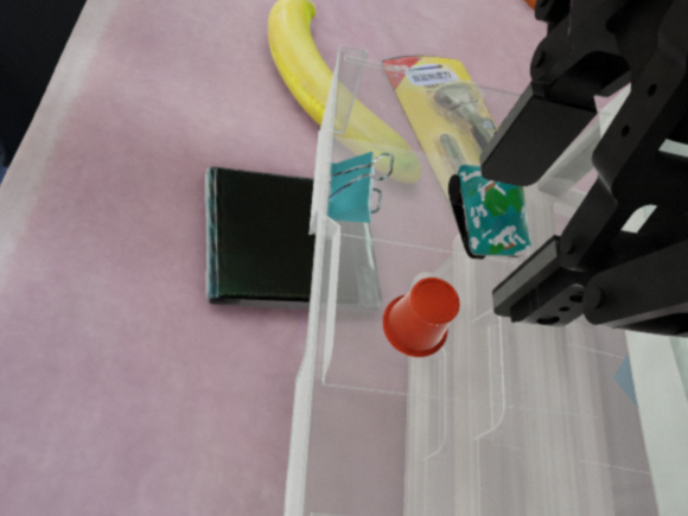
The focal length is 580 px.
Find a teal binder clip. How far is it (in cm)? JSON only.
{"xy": [354, 198], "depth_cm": 27.6}
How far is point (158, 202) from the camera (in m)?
0.400
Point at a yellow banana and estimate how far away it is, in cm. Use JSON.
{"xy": [290, 42], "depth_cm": 46.0}
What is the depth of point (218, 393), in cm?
36.2
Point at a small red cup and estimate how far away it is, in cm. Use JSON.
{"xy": [407, 323], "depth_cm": 24.9}
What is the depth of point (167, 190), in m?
0.406
